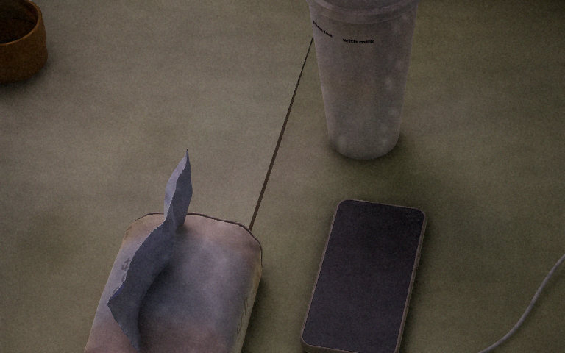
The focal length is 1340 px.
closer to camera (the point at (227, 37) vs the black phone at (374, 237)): black phone at (374, 237)
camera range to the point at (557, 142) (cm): 110.4
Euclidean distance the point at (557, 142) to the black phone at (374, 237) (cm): 18.9
